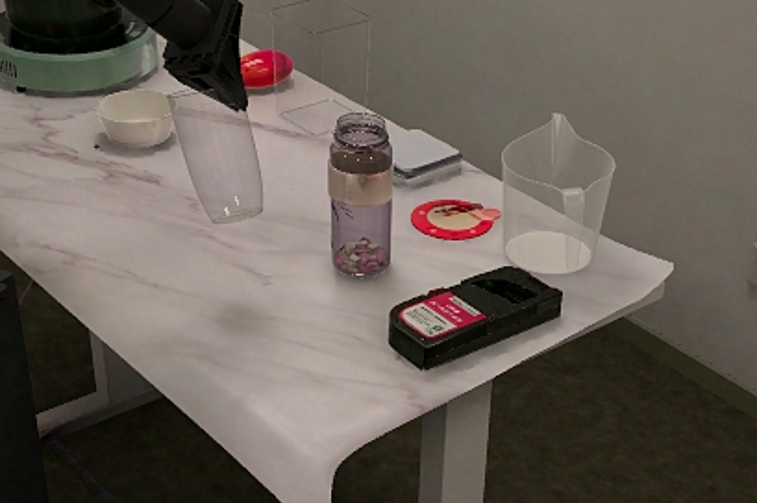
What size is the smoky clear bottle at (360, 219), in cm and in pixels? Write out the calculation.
True size ≈ 20.8 cm
Opposite edges: (360, 112), (360, 277)
Apparent size = 277 − 112 = 165 px
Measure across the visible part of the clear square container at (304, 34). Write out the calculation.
True size ≈ 14.4 cm
Opposite edges: (274, 69), (368, 64)
Apparent size = √((368 − 274)² + (69 − 64)²) = 94 px
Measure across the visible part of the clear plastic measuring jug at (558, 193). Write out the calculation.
True size ≈ 13.6 cm
Opposite edges: (503, 193), (608, 193)
Apparent size = 608 − 503 = 105 px
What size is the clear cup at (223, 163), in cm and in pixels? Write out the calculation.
True size ≈ 15.7 cm
Opposite edges: (202, 90), (240, 221)
Apparent size = √((240 − 202)² + (221 − 90)²) = 136 px
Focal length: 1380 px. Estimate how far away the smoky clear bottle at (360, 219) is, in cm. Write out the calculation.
Distance from the camera = focal length × true size / apparent size = 1380 × 20.8 / 165 = 174.0 cm
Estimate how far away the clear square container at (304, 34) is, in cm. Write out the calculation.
Distance from the camera = focal length × true size / apparent size = 1380 × 14.4 / 94 = 211.4 cm
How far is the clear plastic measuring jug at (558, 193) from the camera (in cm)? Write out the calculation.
Distance from the camera = focal length × true size / apparent size = 1380 × 13.6 / 105 = 178.7 cm
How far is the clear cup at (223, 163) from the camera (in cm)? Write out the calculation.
Distance from the camera = focal length × true size / apparent size = 1380 × 15.7 / 136 = 159.3 cm
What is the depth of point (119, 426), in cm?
265.4
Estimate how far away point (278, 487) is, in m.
1.475
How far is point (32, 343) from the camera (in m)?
2.861
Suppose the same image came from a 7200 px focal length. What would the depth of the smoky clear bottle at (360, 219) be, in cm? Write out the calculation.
Distance from the camera = focal length × true size / apparent size = 7200 × 20.8 / 165 = 907.6 cm
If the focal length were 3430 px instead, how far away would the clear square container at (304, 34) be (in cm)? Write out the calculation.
Distance from the camera = focal length × true size / apparent size = 3430 × 14.4 / 94 = 525.4 cm
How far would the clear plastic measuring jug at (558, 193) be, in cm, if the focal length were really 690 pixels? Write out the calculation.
Distance from the camera = focal length × true size / apparent size = 690 × 13.6 / 105 = 89.4 cm
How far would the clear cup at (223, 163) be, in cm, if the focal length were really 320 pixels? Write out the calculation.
Distance from the camera = focal length × true size / apparent size = 320 × 15.7 / 136 = 36.9 cm
